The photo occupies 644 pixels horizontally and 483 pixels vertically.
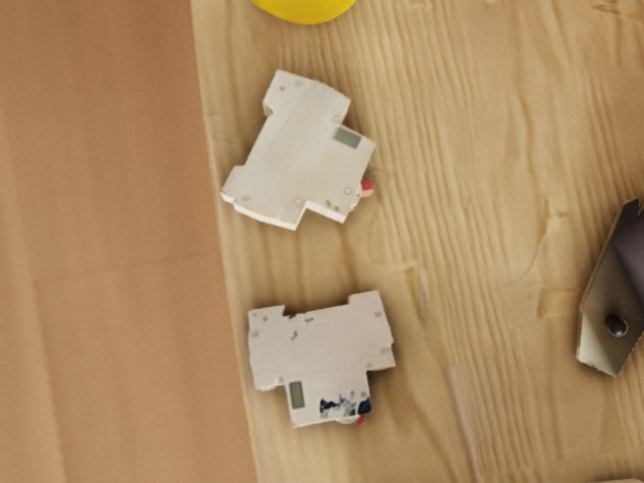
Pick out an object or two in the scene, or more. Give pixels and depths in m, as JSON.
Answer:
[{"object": "wide white circuit breaker", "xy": [320, 178], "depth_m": 0.613}]

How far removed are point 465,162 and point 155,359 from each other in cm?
49.9

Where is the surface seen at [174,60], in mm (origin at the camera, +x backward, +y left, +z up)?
(-1088, 139, 170)

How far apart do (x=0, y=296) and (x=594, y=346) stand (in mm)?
620

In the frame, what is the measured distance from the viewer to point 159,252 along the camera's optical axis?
1.073m

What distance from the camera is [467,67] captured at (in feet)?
2.154

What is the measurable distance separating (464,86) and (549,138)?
0.057 meters

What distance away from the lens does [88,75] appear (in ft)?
3.557

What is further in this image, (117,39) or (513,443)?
(117,39)

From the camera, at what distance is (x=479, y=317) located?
645mm

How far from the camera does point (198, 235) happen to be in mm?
1075

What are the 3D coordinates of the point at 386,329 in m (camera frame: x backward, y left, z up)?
(-0.625, -0.035, -0.048)

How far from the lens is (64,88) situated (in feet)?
3.552

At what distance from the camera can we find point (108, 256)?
1071 mm

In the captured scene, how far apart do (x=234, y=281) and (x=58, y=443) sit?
48.4cm

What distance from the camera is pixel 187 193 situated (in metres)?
1.078

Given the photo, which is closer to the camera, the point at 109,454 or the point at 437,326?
the point at 437,326
